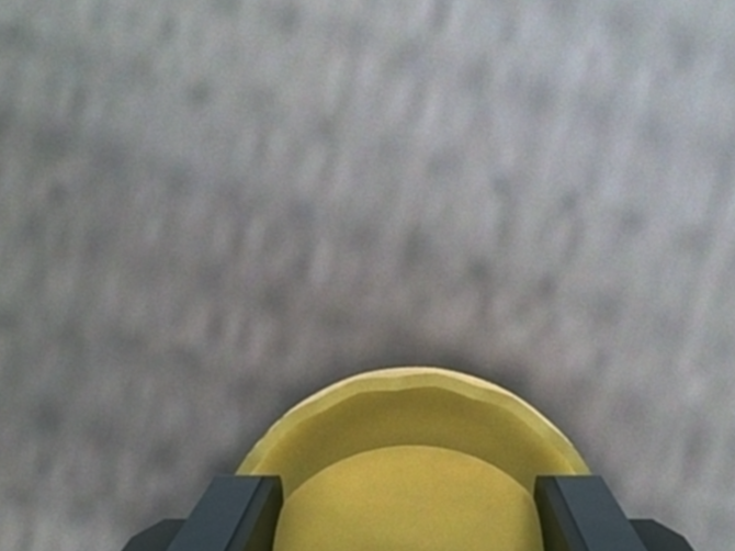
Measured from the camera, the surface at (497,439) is 13 cm away.
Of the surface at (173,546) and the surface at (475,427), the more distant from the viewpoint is the surface at (475,427).
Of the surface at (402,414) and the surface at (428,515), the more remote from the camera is the surface at (402,414).
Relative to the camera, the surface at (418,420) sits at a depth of 13 cm.
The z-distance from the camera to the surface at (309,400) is 11 cm.
